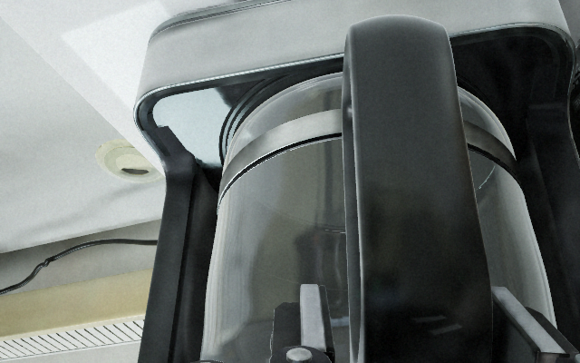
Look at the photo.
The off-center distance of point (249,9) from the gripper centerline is 5 cm left.
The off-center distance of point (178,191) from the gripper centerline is 9 cm left.
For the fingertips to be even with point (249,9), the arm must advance 14 cm.
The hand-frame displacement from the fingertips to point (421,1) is 2 cm right, 9 cm up and 11 cm forward.
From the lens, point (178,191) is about 30 cm away.
